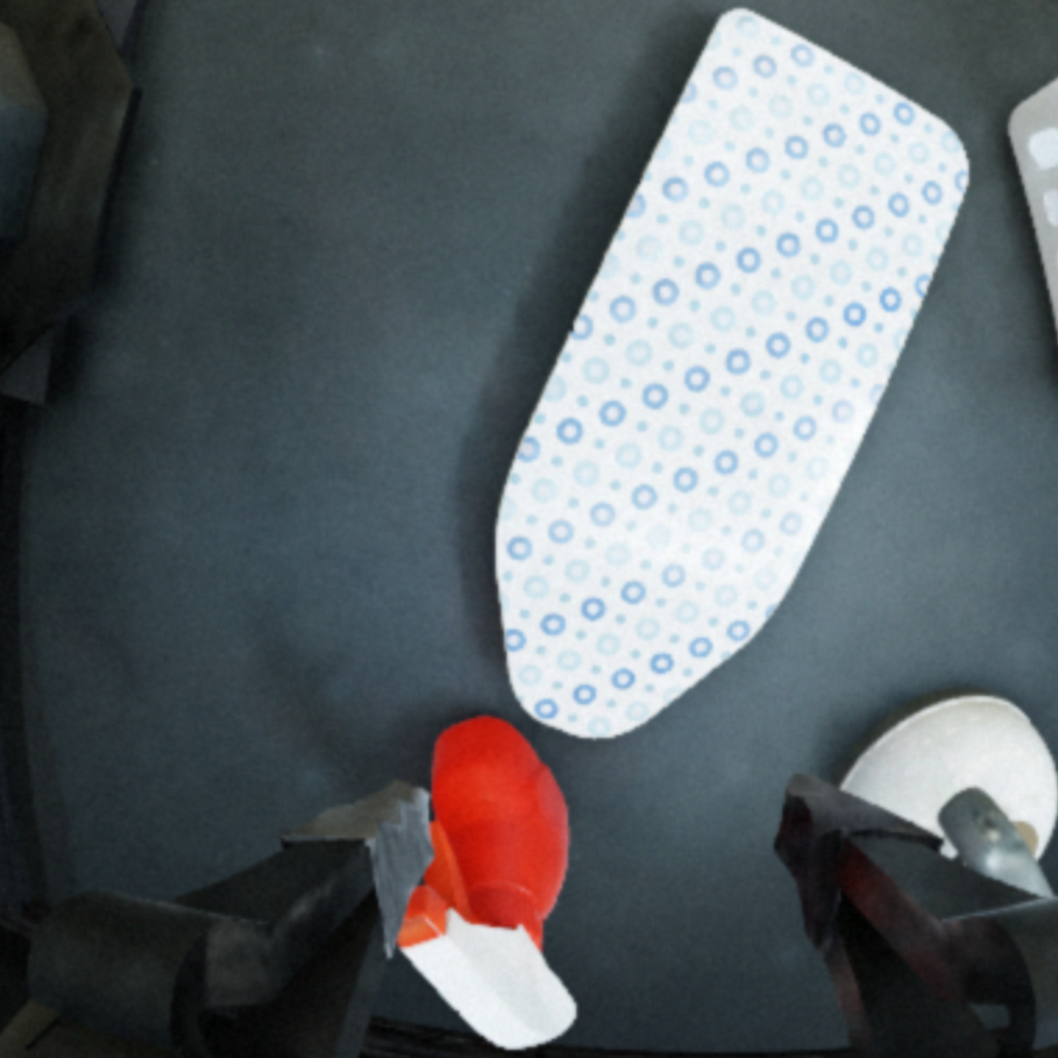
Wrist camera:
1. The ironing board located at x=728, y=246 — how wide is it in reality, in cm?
I'd put it at 11.5 cm.
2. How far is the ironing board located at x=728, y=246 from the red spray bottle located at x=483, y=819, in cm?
Just about 23.0 cm.
